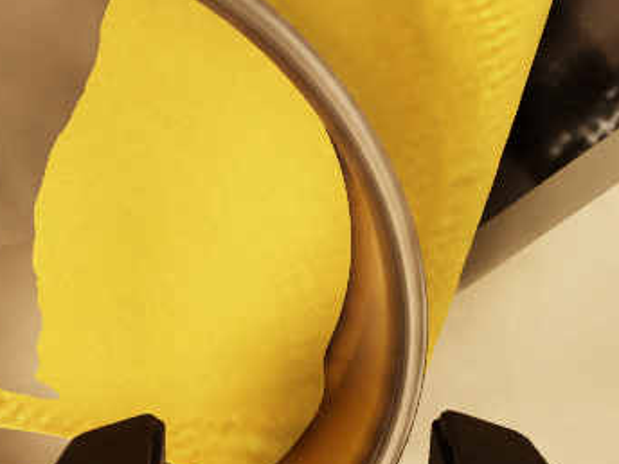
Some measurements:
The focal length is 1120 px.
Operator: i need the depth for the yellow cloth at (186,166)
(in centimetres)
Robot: Its depth is about 14.5 cm.
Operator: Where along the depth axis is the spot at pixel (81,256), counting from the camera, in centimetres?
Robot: 15.1 cm or so.
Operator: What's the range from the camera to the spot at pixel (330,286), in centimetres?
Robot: Roughly 15.2 cm.
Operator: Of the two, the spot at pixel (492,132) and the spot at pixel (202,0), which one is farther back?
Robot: The spot at pixel (492,132), I'd say.
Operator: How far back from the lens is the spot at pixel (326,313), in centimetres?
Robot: Depth: 15.3 cm.
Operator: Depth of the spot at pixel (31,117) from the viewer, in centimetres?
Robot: 14.3 cm from the camera.
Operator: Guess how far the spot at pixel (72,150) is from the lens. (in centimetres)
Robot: The depth is 14.5 cm.
